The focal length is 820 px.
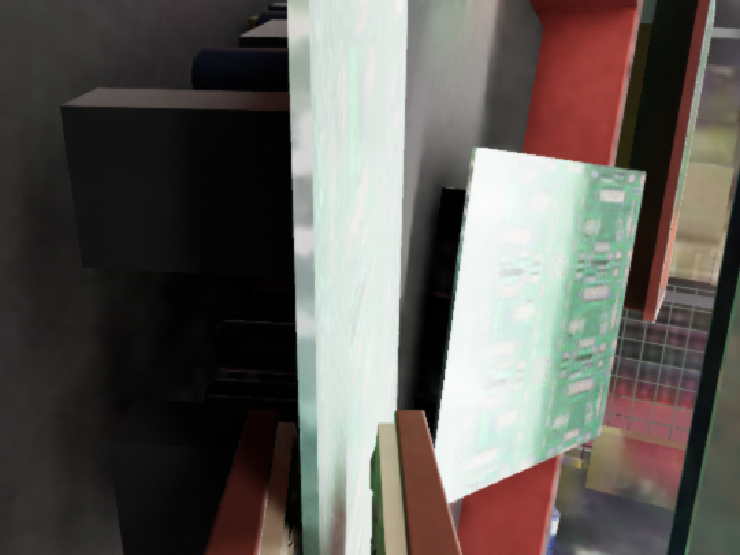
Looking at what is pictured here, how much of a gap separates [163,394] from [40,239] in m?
0.048

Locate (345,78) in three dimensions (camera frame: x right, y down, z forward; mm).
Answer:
(-2, -20, 81)

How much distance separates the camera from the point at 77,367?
0.135 metres

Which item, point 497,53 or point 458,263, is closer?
point 458,263

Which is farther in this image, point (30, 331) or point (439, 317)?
point (439, 317)

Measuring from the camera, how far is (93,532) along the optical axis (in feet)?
0.480

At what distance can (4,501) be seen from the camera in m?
0.124

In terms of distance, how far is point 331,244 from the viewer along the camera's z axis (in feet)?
0.251

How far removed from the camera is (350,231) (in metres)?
0.093

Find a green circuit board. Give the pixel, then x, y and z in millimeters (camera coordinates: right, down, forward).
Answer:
(494,425), at (49, 58, 323)

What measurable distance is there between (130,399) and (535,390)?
0.227 metres

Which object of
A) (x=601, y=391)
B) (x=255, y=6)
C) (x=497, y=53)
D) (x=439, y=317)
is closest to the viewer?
(x=255, y=6)

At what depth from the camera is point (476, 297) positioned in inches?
11.61

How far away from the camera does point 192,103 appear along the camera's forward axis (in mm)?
85

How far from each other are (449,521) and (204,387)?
0.104m

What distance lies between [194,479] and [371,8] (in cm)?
6.3

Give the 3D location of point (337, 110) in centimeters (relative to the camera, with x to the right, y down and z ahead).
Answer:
(-0.3, -1.5, 7.6)

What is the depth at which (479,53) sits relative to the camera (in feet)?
1.074
